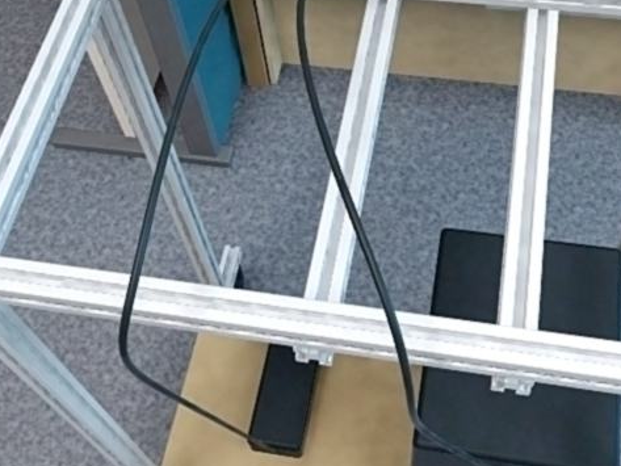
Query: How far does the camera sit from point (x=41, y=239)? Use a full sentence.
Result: From the viewpoint of this photo, point (x=41, y=239) is 1203 millimeters away.
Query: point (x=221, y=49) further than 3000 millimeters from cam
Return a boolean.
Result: False
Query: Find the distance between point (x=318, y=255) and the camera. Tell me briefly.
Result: The depth of point (x=318, y=255) is 468 millimeters.
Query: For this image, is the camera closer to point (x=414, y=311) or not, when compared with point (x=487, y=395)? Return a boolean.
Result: False
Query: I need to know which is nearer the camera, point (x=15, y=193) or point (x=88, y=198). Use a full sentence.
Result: When point (x=15, y=193) and point (x=88, y=198) are compared by distance to the camera, the closer is point (x=15, y=193).
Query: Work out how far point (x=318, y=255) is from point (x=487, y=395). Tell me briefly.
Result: The straight-line distance between point (x=318, y=255) and point (x=487, y=395) is 277 millimeters.
